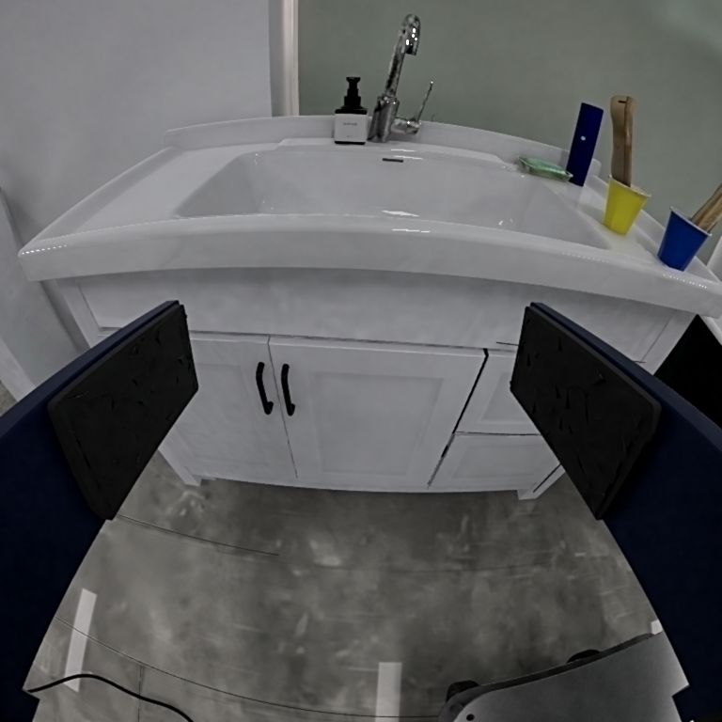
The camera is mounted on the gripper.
Is it the chrome tap at (386, 121) or the toothbrush sachet at (619, 128) that's farther from the camera?
the chrome tap

Measure how much further back the yellow cup at (616, 215) is relative to the point at (162, 347). Roughly is fine.
34 centimetres

the blue cup at (671, 247) or the soap dispenser at (349, 133) nearer to camera
the blue cup

Do you think the point at (225, 357) or the point at (303, 456) is closer to the camera?
the point at (225, 357)

So how far away from us is the point at (315, 473) in this picture? Roughly is fine.
72 centimetres

Report the depth difference of the point at (541, 476) with respect to the point at (224, 345). Roughly is fine.
29 centimetres

Estimate the distance from the camera to the dark blue container at (590, 127). Roughly is fine.
50 centimetres

how far away is the point at (573, 346) from the camera in this shot
Roughly is fine.
6 centimetres

